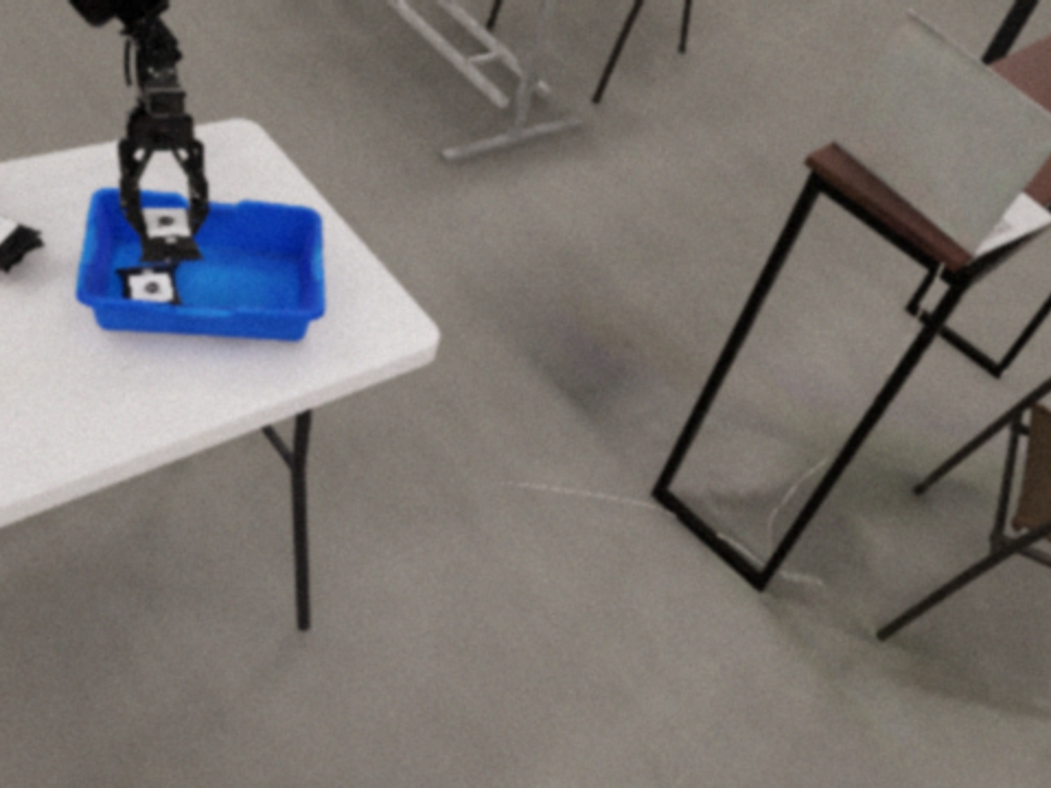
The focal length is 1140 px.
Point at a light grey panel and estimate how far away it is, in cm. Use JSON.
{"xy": [968, 180], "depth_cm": 181.6}
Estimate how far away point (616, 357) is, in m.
2.892
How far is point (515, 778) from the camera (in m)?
2.069
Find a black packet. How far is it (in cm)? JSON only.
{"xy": [167, 233], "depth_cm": 150.6}
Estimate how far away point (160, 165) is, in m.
1.811
